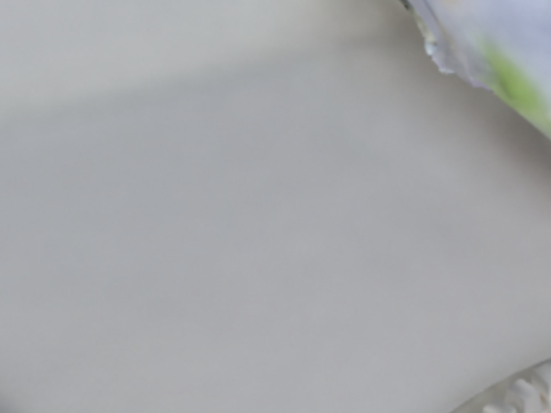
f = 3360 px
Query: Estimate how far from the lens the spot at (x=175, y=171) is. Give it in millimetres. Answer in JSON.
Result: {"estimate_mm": 634}
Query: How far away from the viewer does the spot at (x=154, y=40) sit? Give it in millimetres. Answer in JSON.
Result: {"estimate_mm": 651}
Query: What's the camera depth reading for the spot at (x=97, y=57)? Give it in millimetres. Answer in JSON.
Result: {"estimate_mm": 649}
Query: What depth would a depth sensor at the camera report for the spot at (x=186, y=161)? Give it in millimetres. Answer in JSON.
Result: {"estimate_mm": 636}
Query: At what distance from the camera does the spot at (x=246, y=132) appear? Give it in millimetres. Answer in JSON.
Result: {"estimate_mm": 641}
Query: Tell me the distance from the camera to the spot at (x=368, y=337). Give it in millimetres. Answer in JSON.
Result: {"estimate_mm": 597}
